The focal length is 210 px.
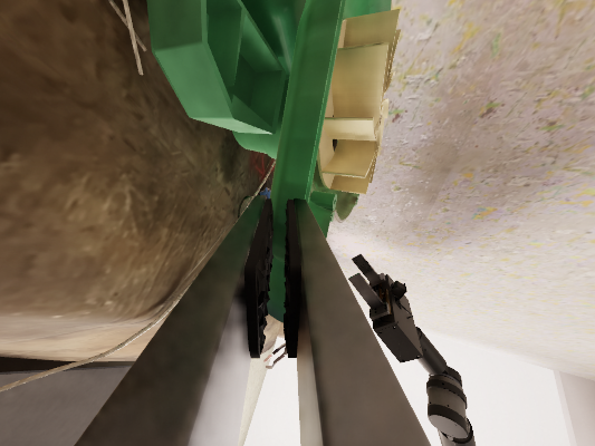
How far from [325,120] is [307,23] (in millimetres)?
41

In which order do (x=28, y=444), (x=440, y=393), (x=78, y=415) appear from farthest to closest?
(x=440, y=393) > (x=78, y=415) > (x=28, y=444)

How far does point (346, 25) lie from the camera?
0.116 m

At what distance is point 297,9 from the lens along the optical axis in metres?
0.104

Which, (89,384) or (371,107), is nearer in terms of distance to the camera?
(371,107)

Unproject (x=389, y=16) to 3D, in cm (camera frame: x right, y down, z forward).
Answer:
(4.6, -10.5, 10.8)

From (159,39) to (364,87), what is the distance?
0.093m

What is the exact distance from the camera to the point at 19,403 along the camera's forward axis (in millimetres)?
168

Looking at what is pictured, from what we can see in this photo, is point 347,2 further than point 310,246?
Yes

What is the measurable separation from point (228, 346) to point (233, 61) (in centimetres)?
10.0

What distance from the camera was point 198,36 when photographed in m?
0.068

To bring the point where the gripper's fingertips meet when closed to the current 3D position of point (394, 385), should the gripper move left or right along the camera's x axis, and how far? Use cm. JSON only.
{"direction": "right", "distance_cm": 1.6}

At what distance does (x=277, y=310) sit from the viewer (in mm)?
82

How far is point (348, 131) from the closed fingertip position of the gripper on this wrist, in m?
0.071

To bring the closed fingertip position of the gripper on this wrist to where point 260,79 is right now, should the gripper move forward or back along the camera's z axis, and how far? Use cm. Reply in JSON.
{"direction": "forward", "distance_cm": 3.8}

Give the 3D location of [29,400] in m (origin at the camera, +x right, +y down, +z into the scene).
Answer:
(-0.240, 0.160, 0.174)

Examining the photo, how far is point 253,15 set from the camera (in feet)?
0.326

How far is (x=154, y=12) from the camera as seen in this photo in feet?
0.238

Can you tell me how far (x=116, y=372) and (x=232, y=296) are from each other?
35.1cm

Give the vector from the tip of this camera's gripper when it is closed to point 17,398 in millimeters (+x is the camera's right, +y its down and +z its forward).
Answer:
(-234, 150, 86)

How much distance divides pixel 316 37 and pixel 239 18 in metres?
0.036

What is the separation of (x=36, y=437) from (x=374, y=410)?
35.4cm

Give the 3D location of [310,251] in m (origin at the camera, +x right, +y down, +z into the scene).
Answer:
(0.002, 0.006, 0.040)

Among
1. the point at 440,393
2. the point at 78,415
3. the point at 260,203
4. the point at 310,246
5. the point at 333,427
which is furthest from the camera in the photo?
the point at 440,393

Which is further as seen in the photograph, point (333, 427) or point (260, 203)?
point (260, 203)

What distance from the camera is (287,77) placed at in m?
0.129

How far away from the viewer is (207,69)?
7.5 cm
